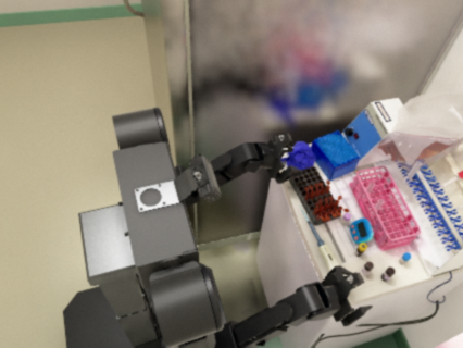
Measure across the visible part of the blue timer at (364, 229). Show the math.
Real span ~ 6.6 cm
Opposite edges: (351, 234), (372, 227)
Span in the image = sqrt((372 - 351)**2 + (234 - 227)**2) = 22 px
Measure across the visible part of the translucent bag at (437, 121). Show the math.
Real span ~ 18.1 cm
Opposite edges: (424, 93), (449, 144)
Span in the image = sqrt((449 - 424)**2 + (144 - 93)**2) = 57 px
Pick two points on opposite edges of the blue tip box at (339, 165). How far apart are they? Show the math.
Real span ~ 13.1 cm
Opposite edges: (316, 156), (352, 171)
Span in the image = sqrt((352 - 316)**2 + (171 - 156)**2) = 39 px
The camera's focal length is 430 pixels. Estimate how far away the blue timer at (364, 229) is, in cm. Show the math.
Depth = focal length * real span / span in the image = 430 * 6.6 / 22 = 129.0 cm
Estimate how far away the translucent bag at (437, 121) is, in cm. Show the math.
Depth = focal length * real span / span in the image = 430 * 18.1 / 57 = 136.5 cm
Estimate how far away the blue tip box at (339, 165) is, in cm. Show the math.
Depth = focal length * real span / span in the image = 430 * 13.1 / 39 = 144.4 cm
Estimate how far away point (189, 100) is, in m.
1.215
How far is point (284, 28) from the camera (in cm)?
110.4
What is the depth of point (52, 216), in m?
2.193
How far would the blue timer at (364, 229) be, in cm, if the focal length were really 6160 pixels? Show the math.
Depth = focal length * real span / span in the image = 6160 * 6.6 / 22 = 1848.0 cm
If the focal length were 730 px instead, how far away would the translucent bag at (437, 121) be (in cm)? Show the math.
Depth = focal length * real span / span in the image = 730 * 18.1 / 57 = 231.8 cm
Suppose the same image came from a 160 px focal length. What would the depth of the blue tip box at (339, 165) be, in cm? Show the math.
Depth = focal length * real span / span in the image = 160 * 13.1 / 39 = 53.7 cm
